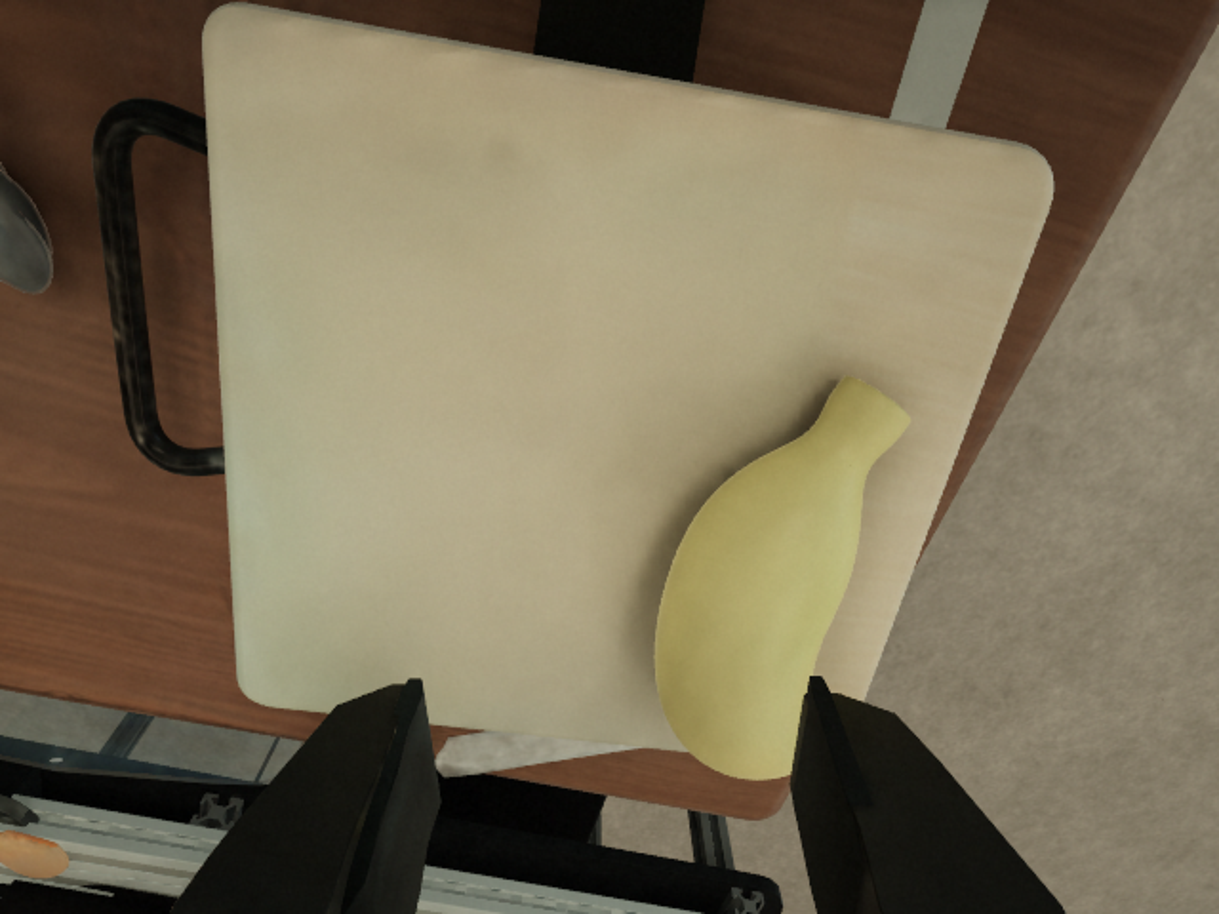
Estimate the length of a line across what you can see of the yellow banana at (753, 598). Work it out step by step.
Actual size ≈ 7.2 cm
Opposite edges: (699, 761), (813, 424)
Size in pixels = √((813 - 699)² + (761 - 424)²) = 356 px
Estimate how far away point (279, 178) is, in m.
0.13
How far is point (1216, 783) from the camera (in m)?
1.33
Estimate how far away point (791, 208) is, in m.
0.13
